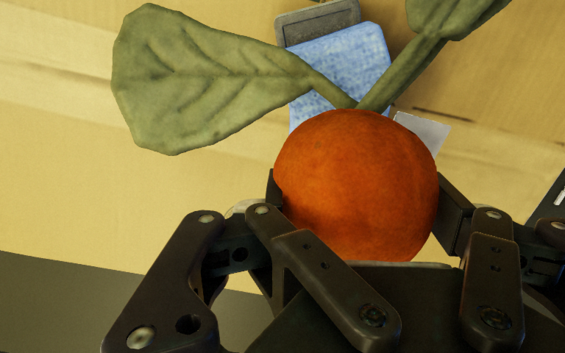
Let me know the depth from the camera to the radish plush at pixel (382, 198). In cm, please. Approximately 12.2cm.
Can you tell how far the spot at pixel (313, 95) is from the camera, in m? It's 0.199m away.
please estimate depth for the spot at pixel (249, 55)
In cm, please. Close to 16.1cm.
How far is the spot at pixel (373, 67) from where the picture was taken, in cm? It's 19.2cm away.
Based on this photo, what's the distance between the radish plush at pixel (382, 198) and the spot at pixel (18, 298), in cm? Best guess: 85.7cm.
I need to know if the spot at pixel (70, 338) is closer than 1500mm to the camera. Yes
